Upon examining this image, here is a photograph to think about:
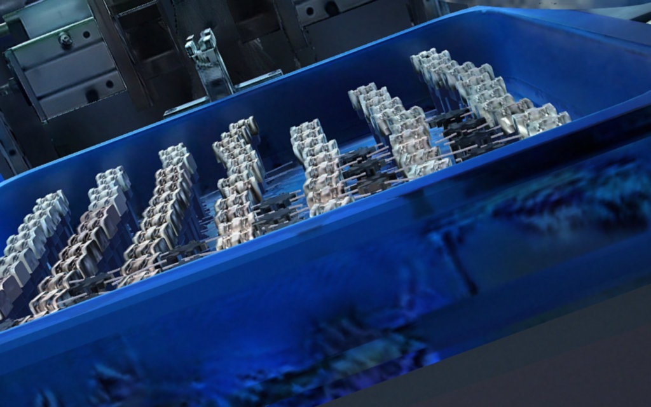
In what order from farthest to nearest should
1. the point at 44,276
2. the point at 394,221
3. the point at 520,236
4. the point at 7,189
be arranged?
the point at 7,189
the point at 44,276
the point at 520,236
the point at 394,221

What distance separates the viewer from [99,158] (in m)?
0.509

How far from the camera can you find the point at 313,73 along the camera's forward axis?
1.655 ft

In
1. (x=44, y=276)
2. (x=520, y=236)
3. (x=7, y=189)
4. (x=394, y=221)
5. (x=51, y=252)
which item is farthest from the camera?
(x=7, y=189)

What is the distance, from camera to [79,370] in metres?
0.256

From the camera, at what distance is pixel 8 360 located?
238 mm

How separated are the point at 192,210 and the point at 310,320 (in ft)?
0.720

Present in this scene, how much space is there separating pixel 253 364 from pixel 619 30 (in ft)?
0.706

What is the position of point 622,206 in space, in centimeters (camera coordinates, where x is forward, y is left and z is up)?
(25.8, -10.4, -0.1)

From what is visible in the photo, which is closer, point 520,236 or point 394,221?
point 394,221

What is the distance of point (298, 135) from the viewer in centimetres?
42.0

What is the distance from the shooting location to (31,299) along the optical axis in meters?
0.405

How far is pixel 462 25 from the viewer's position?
19.59 inches

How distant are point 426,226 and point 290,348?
0.065m

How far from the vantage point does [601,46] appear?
33.0 cm

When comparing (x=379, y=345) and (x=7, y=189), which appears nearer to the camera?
(x=379, y=345)

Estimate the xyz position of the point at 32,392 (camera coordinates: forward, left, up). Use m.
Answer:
(0.257, 0.102, -0.066)

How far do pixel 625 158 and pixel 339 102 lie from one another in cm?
28.5

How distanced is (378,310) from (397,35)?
288mm

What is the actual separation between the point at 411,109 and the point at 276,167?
0.519ft

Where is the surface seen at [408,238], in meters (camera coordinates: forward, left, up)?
(0.252, -0.028, -0.012)

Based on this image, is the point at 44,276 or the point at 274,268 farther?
the point at 44,276

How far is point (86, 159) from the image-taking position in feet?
1.666
